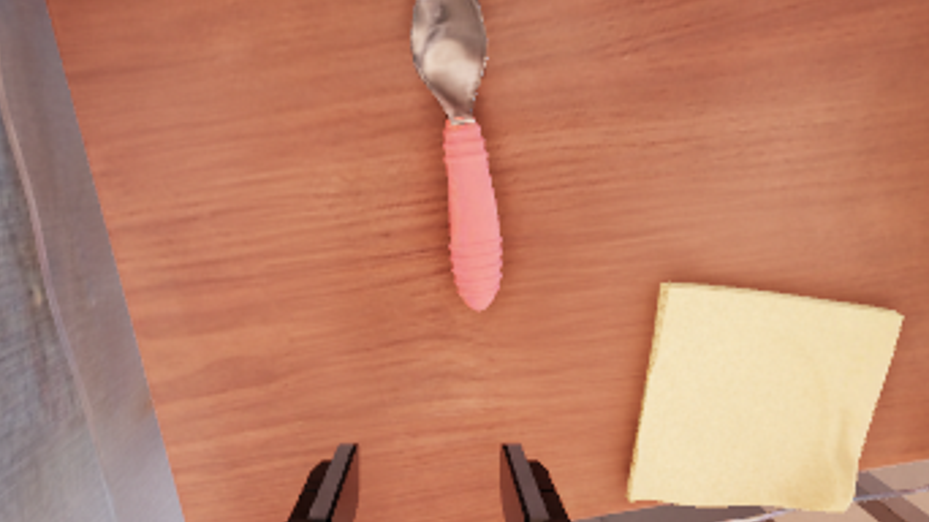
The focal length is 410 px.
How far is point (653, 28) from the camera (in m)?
0.17
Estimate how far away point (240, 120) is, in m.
0.18
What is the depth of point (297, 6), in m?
0.17
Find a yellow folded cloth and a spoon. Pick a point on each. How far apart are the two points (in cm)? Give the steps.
Yellow folded cloth: at (791, 433), depth ≈ 18.8 cm
Spoon: at (454, 17), depth ≈ 17.1 cm
Difference across the image ≈ 23.7 cm
Depth difference = 18.8 − 17.1 = 1.7 cm
Total distance = √(difference across the image² + depth difference²) = √(23.7² + 1.7²) = 23.8 cm
